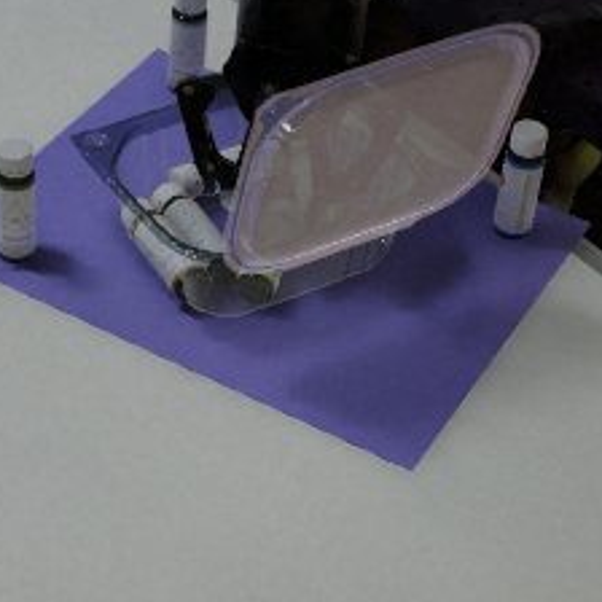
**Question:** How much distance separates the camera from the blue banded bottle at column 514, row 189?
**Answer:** 1.39 metres.

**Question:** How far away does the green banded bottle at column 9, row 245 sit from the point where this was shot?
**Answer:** 1.35 metres.

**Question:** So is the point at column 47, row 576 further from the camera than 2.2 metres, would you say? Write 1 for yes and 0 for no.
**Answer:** 0

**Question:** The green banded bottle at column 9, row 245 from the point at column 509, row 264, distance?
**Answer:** 0.31 metres.

